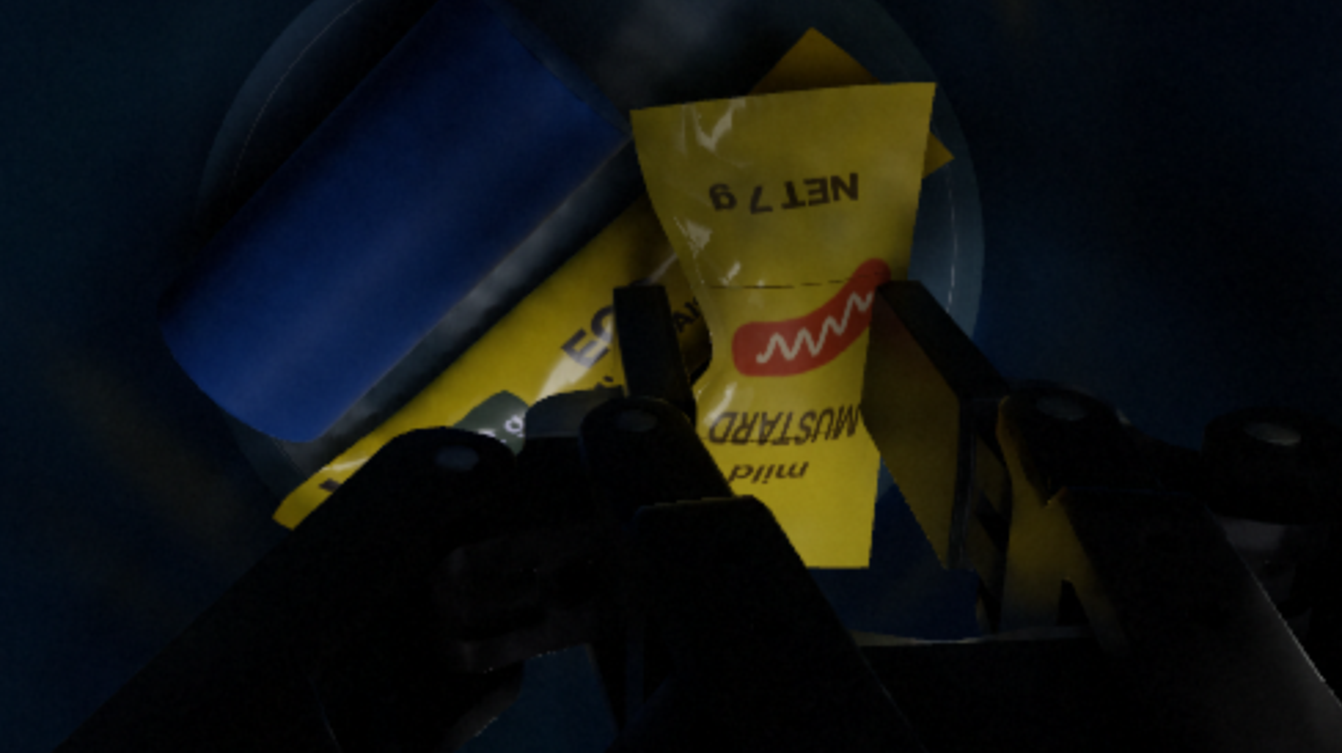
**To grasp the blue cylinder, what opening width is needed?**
0.028 m

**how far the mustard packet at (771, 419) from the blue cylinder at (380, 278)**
0.059 m

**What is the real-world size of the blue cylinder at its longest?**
0.062 m

